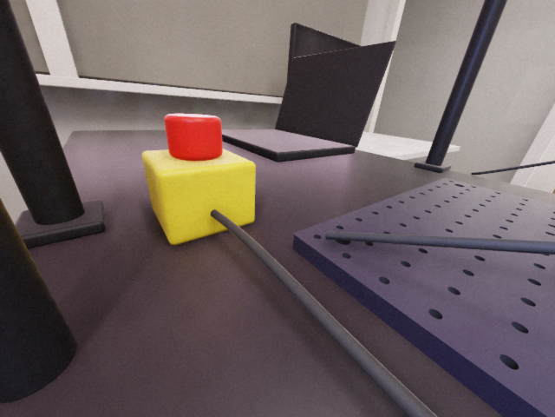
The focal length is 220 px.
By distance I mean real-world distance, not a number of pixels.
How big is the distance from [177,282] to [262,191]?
0.157 meters

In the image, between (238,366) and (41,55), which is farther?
(41,55)

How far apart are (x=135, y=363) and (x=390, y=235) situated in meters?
0.131

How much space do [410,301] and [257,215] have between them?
0.443 ft

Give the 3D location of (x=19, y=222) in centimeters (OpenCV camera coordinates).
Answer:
(-18.1, 1.0, 15.1)

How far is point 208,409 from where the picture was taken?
0.245 ft

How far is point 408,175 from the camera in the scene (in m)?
0.379

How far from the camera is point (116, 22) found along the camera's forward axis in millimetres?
788

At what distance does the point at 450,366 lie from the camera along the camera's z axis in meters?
0.089

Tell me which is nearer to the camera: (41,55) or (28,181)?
(28,181)

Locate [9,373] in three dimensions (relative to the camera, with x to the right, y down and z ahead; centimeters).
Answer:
(-8.5, 5.2, 6.8)

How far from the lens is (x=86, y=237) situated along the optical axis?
15.7cm

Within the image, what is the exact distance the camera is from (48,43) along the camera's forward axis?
0.692 metres

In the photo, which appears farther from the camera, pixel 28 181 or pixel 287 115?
pixel 287 115

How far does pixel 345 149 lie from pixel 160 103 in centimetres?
90.9

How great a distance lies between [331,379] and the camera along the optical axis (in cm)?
8.5

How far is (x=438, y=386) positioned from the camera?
86 mm
